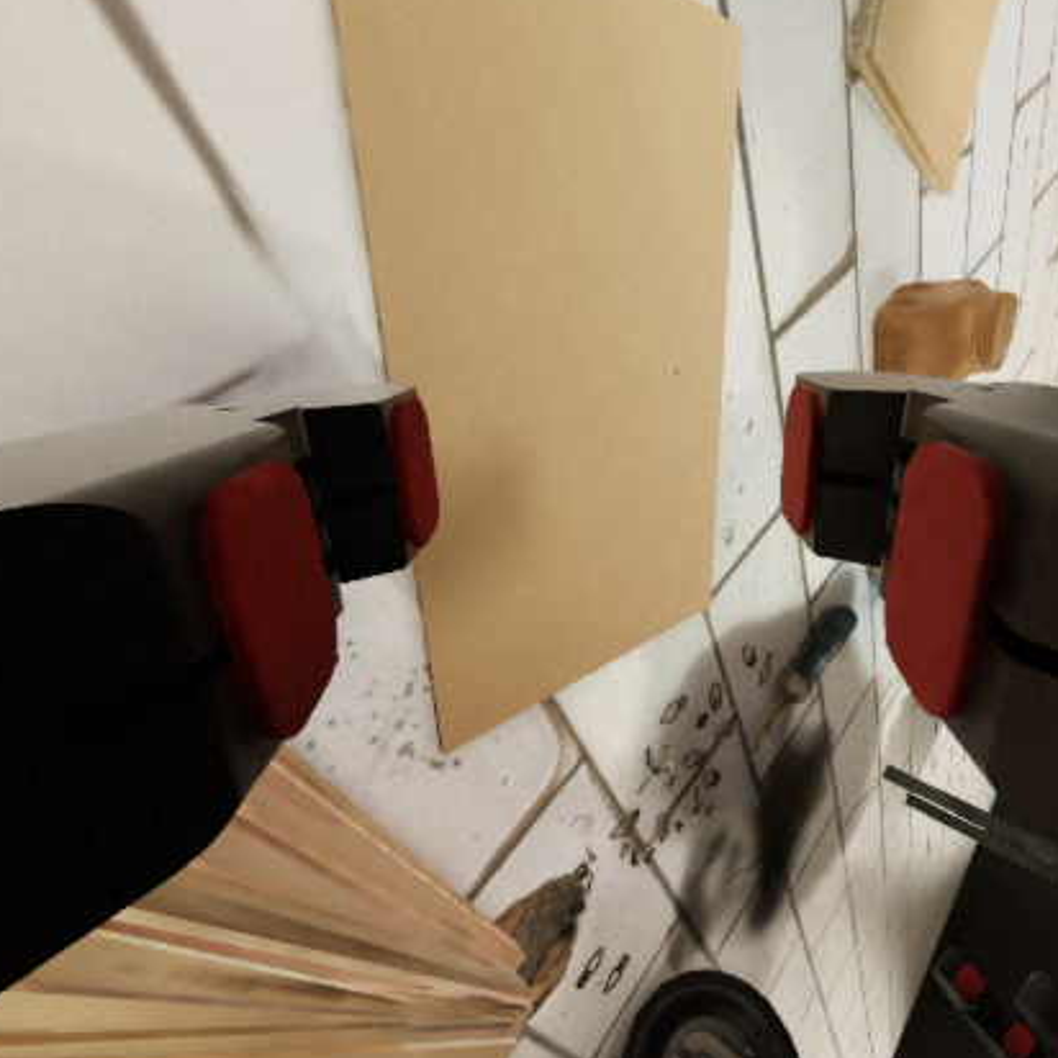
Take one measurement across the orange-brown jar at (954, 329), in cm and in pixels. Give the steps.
Physical size ≈ 11.6 cm
Opposite edges: (873, 329), (1013, 329)
Apparent size = 1013 - 873 = 140 px
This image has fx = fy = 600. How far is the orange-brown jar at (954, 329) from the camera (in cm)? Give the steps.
Distance = focal length · physical size / apparent size = 600 · 11.6 / 140 = 49.7 cm
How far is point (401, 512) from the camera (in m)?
0.14
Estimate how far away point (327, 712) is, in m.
0.23
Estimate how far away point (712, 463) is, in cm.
37.9
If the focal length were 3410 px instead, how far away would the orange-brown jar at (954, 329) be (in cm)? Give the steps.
Distance = focal length · physical size / apparent size = 3410 · 11.6 / 140 = 282.5 cm
